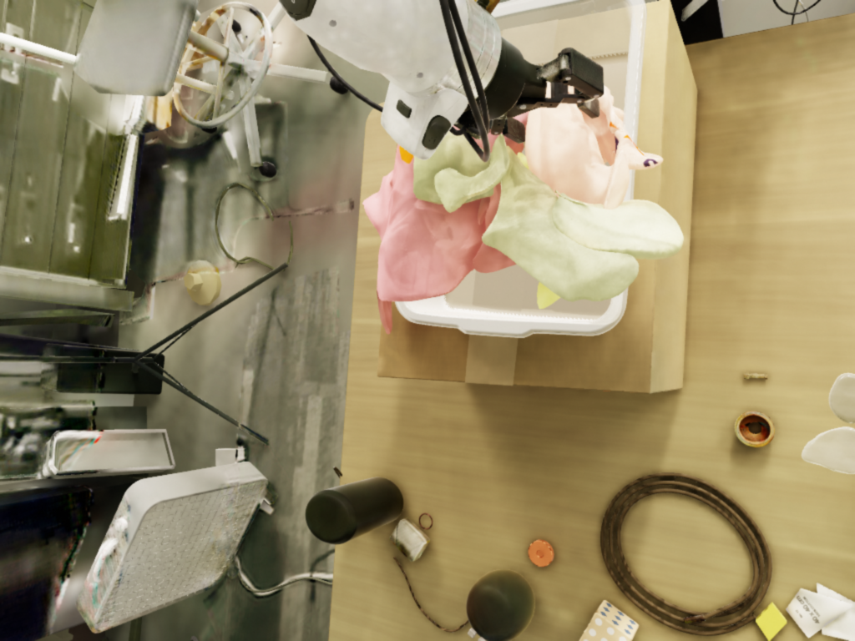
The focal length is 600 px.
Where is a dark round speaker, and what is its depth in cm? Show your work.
Position in the image: (496, 613)
Edges: (465, 605), (535, 605)
Span in the image = 535 - 465 = 70 px
Physical span ~ 10.8 cm
Depth = focal length * physical span / span in the image = 600 * 10.8 / 70 = 92.6 cm
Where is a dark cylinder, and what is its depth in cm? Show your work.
Position in the image: (349, 522)
Edges: (347, 484), (361, 535)
Span in the image = sqrt((361 - 347)**2 + (535 - 484)**2) = 53 px
Physical span ~ 8.7 cm
Depth = focal length * physical span / span in the image = 600 * 8.7 / 53 = 98.5 cm
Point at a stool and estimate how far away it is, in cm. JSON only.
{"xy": [119, 57], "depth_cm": 191.5}
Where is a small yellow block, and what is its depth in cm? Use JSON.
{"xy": [772, 617], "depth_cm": 78.7}
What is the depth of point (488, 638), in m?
0.886
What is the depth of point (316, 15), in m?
0.398
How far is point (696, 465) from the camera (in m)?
0.856
